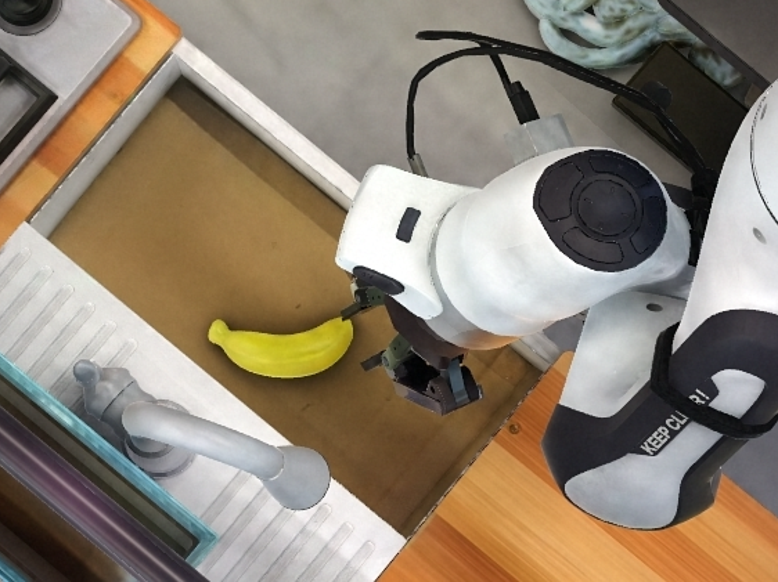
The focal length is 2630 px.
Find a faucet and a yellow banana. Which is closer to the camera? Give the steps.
Faucet: at (148, 429), depth ~ 148.2 cm
Yellow banana: at (263, 358), depth ~ 176.0 cm
Depths: 148.2 < 176.0
Closer to the camera: faucet
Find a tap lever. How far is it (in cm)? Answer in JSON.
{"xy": [98, 378], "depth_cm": 163.1}
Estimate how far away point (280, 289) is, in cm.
179.0
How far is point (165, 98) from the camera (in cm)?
179.4
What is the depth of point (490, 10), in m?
2.304
